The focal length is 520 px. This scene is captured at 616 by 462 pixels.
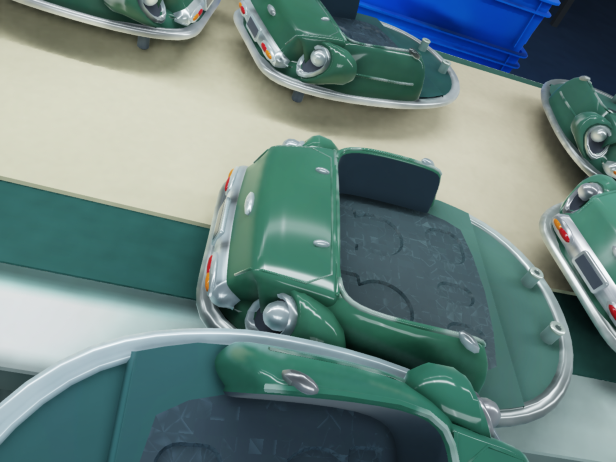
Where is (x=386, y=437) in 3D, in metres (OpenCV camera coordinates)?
(0.028, 0.072, 0.181)

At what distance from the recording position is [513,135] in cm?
48.5

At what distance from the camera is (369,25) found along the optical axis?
0.470 meters

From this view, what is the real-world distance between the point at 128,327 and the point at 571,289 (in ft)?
0.928

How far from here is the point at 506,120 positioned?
0.504 meters

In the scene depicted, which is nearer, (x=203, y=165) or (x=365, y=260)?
(x=365, y=260)

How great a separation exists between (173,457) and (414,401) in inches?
2.93

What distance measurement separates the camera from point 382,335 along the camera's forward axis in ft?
0.647

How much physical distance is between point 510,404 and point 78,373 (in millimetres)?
174

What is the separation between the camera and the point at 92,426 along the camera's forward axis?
15.1 cm

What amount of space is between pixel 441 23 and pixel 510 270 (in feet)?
2.517

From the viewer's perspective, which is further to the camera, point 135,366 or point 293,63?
point 293,63

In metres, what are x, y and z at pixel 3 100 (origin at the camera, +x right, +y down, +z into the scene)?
(-0.182, -0.078, 0.309)

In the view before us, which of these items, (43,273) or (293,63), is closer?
(43,273)

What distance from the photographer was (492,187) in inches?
16.10

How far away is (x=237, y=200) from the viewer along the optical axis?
0.799 feet

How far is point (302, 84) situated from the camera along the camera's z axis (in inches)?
14.32
